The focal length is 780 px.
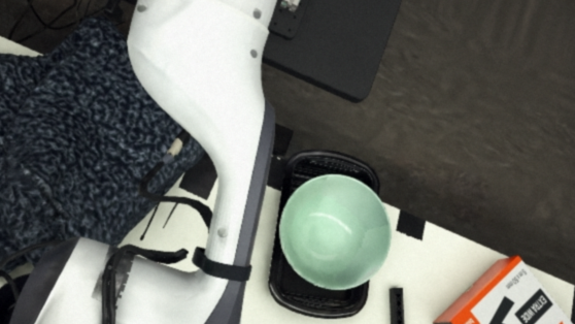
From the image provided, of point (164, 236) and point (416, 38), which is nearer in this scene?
point (164, 236)

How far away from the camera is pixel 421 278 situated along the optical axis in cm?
122.2

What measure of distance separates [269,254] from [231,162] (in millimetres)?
555

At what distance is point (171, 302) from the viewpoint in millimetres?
631

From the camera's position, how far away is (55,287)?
610mm

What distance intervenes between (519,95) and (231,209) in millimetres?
1766

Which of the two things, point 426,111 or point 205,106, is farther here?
point 426,111

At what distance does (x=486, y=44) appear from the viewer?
2.248 metres

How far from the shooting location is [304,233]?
118.3cm

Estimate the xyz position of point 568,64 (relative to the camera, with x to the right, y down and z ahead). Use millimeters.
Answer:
(835, -290, 2303)

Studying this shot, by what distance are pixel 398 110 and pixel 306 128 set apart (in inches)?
10.64

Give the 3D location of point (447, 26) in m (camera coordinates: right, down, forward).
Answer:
(0.460, -0.389, 2.230)

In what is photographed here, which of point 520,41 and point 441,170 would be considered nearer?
point 441,170

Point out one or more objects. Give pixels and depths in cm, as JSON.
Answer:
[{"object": "pale green bowl", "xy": [331, 244], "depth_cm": 119.0}]

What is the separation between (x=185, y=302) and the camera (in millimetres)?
634

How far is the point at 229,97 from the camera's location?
0.619 m

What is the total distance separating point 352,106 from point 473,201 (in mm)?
422

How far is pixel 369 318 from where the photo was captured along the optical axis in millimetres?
1187
